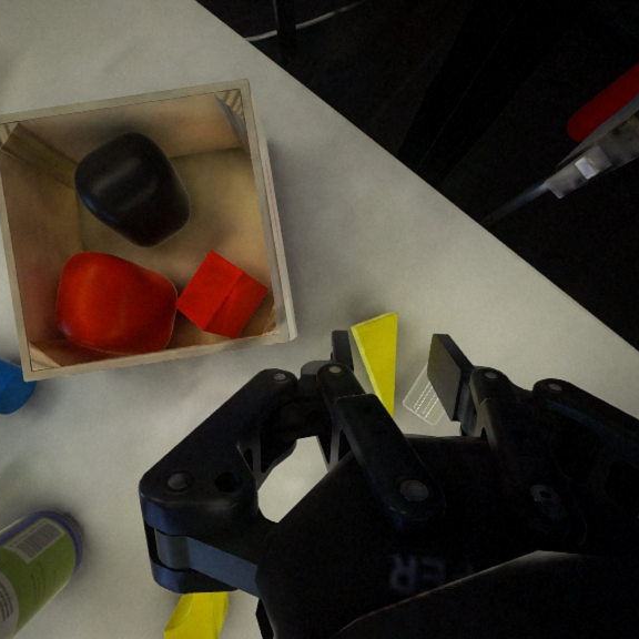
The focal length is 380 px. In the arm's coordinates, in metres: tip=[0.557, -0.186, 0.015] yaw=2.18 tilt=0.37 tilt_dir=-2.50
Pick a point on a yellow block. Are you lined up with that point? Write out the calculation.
Yellow block: at (377, 342)
Spot straight below the gripper: (374, 344)
Gap right in the image: about 0.003 m
Gap up in the image: about 0.002 m
Image right, in the arm's axes = (cos(yaw), sin(yaw)) = (cos(2.18), sin(2.18)) = (-0.572, 0.820)
Image up, in the arm's axes = (-sin(yaw), cos(yaw)) = (-0.820, -0.572)
Move = gap right * image right + gap up * image up = 0.003 * (-0.572, 0.820) + 0.002 * (-0.820, -0.572) = (-0.003, 0.001) m
New position = tip + move = (0.557, -0.186) + (-0.003, 0.001) = (0.554, -0.185) m
Distance to move = sqrt((-0.003)^2 + 0.001^2) = 0.003 m
Lined up (within 0.02 m)? 0.003 < 0.02, so yes
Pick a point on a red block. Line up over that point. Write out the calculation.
Red block: at (209, 307)
Spot straight below the gripper: (374, 344)
Gap right in the image: about -0.092 m
Gap up in the image: about 0.017 m
Image right, in the arm's axes = (cos(yaw), sin(yaw)) = (cos(2.18), sin(2.18)) = (-0.572, 0.820)
Image up, in the arm's axes = (-sin(yaw), cos(yaw)) = (-0.820, -0.572)
Move = gap right * image right + gap up * image up = -0.092 * (-0.572, 0.820) + 0.017 * (-0.820, -0.572) = (0.039, -0.085) m
New position = tip + move = (0.557, -0.186) + (0.039, -0.085) = (0.596, -0.271) m
Distance to move = sqrt(0.039^2 + (-0.085)^2) = 0.094 m
Lined up already (within 0.02 m)? 0.094 >= 0.02, so no
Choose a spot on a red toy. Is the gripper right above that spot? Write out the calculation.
Red toy: at (113, 287)
Spot straight below the gripper: (374, 344)
Gap right in the image: about -0.140 m
Gap up in the image: about 0.025 m
Image right, in the arm's axes = (cos(yaw), sin(yaw)) = (cos(2.18), sin(2.18)) = (-0.572, 0.820)
Image up, in the arm's axes = (-sin(yaw), cos(yaw)) = (-0.820, -0.572)
Move = gap right * image right + gap up * image up = -0.140 * (-0.572, 0.820) + 0.025 * (-0.820, -0.572) = (0.060, -0.129) m
New position = tip + move = (0.557, -0.186) + (0.060, -0.129) = (0.617, -0.315) m
Distance to move = sqrt(0.060^2 + (-0.129)^2) = 0.142 m
Lined up (within 0.02 m)? 0.142 >= 0.02, so no
